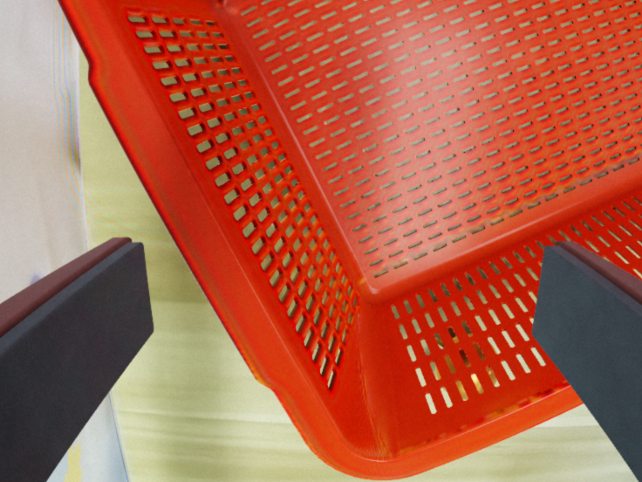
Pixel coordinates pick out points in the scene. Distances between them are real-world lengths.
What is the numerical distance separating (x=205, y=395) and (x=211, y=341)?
40 millimetres

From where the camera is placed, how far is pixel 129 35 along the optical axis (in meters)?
0.164

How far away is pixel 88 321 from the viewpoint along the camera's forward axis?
71 mm

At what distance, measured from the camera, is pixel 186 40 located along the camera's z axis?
0.672 ft

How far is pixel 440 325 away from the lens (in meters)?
0.251

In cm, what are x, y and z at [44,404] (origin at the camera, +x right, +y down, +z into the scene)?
(-3.6, 2.0, 5.6)

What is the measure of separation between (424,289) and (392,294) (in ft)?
0.065

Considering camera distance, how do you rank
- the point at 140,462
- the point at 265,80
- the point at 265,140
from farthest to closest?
the point at 140,462
the point at 265,80
the point at 265,140

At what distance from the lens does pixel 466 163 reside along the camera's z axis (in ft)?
0.892

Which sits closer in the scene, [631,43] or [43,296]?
[43,296]

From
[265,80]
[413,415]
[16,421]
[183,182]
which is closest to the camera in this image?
[16,421]

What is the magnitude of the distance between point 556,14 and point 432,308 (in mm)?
185

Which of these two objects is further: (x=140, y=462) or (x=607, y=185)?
(x=140, y=462)

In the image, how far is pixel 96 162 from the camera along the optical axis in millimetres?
280

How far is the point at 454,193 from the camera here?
0.276 meters

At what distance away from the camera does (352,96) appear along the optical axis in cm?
26.8

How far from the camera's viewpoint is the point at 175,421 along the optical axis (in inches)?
12.69

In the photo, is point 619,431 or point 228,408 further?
point 228,408

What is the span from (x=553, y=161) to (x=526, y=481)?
0.234 metres

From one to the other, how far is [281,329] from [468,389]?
0.295 feet

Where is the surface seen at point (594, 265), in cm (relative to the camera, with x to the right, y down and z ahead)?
(4.7, 0.3, 7.8)

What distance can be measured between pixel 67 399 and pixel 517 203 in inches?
10.40

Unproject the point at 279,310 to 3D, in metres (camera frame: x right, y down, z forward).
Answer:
(-0.016, 0.026, 0.190)
